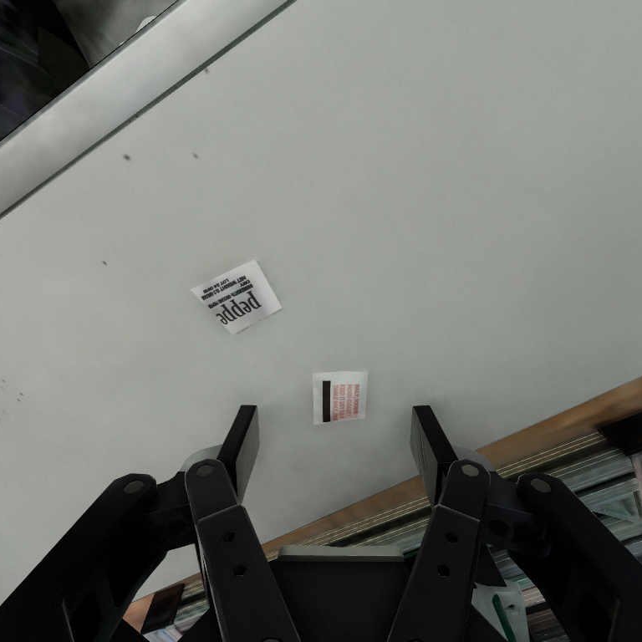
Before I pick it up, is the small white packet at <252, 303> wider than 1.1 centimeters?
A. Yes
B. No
A
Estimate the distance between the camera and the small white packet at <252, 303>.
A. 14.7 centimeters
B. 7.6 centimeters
A
